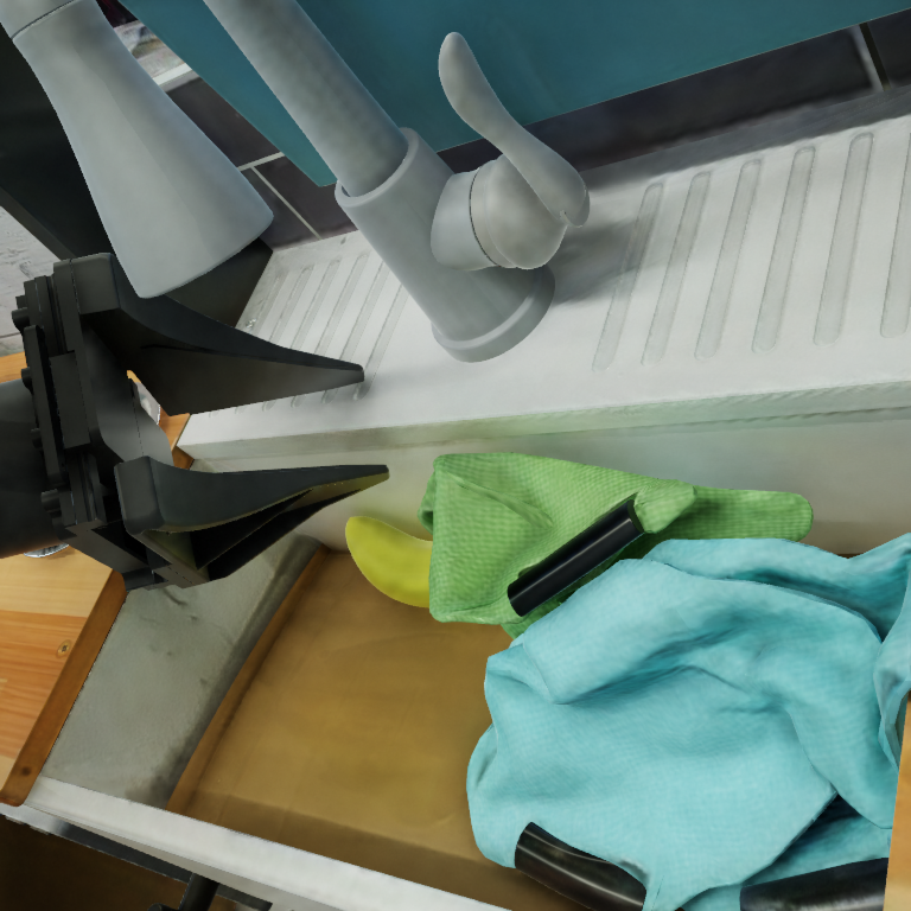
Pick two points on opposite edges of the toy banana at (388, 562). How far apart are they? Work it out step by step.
True size ≈ 2.8 cm
Edge pixels: (378, 589), (401, 531)
Size in pixels = sqrt((401 - 378)^2 + (589 - 531)^2) = 62 px
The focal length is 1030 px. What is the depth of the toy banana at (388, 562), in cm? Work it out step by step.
Distance from the camera = focal length * true size / size in pixels = 1030 * 2.8 / 62 = 46.5 cm
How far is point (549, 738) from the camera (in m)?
0.329
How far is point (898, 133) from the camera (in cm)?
31.8
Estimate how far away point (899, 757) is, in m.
0.229
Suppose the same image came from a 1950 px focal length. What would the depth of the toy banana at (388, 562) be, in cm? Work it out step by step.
Distance from the camera = focal length * true size / size in pixels = 1950 * 2.8 / 62 = 88.1 cm
